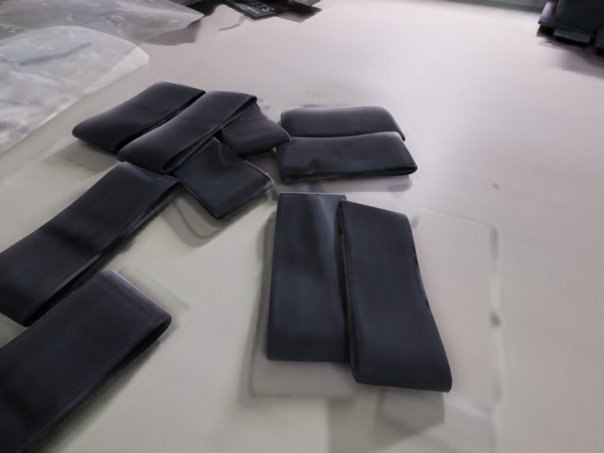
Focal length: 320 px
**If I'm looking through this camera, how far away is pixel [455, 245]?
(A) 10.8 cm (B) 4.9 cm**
(A) 10.8 cm

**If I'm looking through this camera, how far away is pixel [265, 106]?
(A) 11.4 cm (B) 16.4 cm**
(B) 16.4 cm

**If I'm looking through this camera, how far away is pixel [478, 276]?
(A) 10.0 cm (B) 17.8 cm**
(A) 10.0 cm

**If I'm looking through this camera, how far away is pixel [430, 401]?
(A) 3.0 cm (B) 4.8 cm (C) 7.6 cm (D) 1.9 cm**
(C) 7.6 cm

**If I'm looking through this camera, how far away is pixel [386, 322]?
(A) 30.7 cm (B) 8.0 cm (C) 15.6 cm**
(B) 8.0 cm

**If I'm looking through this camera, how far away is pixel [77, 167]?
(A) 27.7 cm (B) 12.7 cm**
(B) 12.7 cm

